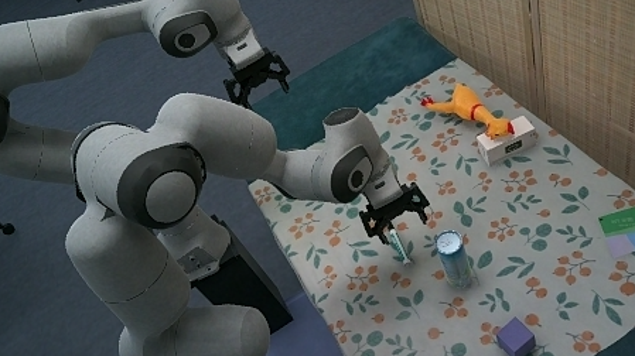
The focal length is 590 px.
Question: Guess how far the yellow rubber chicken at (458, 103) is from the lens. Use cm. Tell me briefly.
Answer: I'd estimate 151 cm.

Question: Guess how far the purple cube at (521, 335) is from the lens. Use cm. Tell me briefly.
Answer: I'd estimate 109 cm.

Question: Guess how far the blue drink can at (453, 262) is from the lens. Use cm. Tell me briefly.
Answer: I'd estimate 117 cm.

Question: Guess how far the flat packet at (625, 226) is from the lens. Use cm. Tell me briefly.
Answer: I'd estimate 120 cm.

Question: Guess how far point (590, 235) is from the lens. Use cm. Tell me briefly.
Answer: I'd estimate 122 cm.

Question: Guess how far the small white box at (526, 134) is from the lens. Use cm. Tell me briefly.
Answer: I'd estimate 138 cm.

